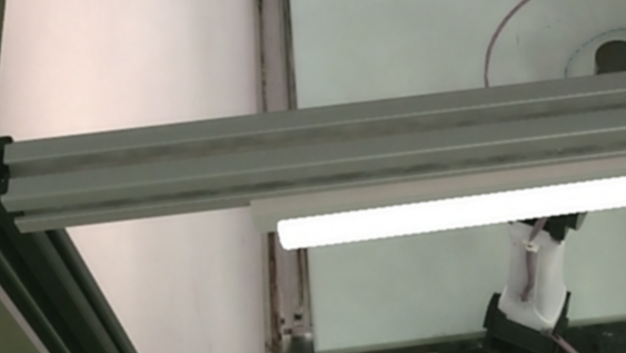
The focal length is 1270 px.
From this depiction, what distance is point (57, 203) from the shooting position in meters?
0.551

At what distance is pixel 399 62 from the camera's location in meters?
1.782

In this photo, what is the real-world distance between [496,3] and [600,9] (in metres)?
0.150

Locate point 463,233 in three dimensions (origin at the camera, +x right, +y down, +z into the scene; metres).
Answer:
(0.193, 0.073, 1.629)

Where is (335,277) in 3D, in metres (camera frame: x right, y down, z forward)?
(0.029, 0.128, 1.619)

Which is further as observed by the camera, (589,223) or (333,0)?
(333,0)

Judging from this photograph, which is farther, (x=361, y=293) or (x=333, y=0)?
(x=333, y=0)

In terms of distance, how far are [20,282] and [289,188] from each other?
0.149 meters

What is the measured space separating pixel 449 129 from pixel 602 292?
1080mm

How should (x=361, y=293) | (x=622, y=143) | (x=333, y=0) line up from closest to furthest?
(x=622, y=143), (x=361, y=293), (x=333, y=0)

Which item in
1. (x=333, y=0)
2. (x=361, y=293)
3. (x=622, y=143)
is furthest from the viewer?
(x=333, y=0)

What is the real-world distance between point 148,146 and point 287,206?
6.5cm

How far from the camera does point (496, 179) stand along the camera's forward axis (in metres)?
0.550

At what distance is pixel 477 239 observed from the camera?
162.2cm

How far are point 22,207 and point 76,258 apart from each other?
9.8 cm

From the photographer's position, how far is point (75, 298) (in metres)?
0.637

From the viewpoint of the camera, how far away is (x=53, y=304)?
658 mm

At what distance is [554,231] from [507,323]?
8.34 inches

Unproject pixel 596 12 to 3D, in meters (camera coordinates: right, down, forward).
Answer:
(0.404, -0.233, 1.787)

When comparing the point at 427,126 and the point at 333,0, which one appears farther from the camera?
the point at 333,0

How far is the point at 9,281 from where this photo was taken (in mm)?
614

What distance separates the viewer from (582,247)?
5.242ft

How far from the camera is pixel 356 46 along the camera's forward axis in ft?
5.926
